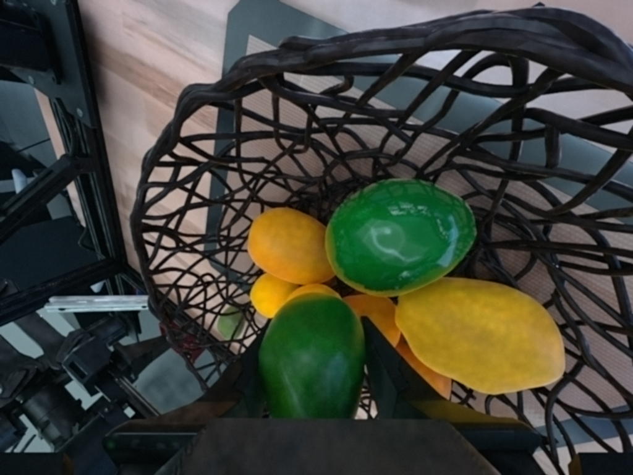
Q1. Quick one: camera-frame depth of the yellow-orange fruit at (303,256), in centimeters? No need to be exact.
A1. 15 cm from the camera.

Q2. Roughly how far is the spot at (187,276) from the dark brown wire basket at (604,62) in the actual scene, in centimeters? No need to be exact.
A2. Looks like 44 cm.

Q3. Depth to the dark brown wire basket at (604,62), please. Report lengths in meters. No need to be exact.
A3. 0.04 m, roughly.

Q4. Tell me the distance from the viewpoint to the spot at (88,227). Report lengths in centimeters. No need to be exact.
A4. Approximately 45 cm.

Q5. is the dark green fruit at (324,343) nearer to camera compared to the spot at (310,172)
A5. yes

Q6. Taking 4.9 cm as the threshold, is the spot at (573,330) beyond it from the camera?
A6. yes

